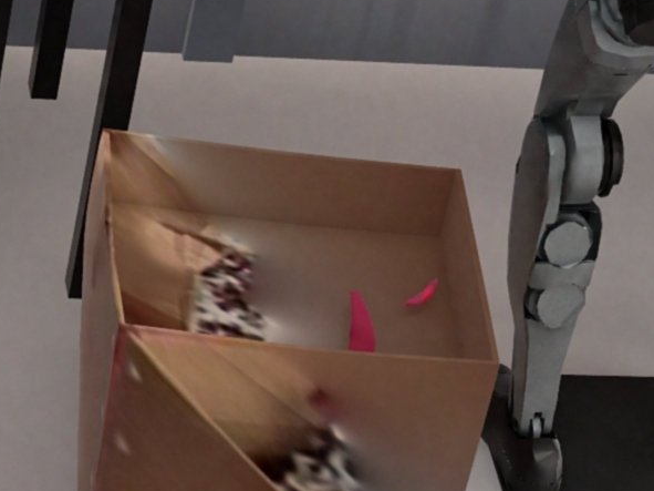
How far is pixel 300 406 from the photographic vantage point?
127.15 inches

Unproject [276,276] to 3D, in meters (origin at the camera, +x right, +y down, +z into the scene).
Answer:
(-0.051, 0.031, 3.407)

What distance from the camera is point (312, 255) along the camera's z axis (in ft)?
11.293

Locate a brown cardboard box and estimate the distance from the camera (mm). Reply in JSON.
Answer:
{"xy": [241, 389], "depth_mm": 3210}

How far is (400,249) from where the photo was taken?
3.473 meters

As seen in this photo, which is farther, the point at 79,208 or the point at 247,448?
the point at 79,208

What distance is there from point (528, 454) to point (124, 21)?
1.988 ft

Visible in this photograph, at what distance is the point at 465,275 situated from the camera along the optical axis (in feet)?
11.065

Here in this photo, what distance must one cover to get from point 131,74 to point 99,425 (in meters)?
0.390

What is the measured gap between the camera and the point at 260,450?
3.262m

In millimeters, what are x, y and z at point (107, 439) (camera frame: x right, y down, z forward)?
(-209, 185, 3236)

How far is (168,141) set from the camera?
11.133 feet

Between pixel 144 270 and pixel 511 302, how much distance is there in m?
0.386

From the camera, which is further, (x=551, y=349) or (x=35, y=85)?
(x=35, y=85)

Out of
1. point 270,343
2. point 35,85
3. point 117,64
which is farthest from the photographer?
point 35,85

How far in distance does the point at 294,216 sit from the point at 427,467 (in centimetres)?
32.5

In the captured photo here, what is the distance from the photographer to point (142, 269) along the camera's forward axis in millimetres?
3369

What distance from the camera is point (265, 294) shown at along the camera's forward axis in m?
3.384
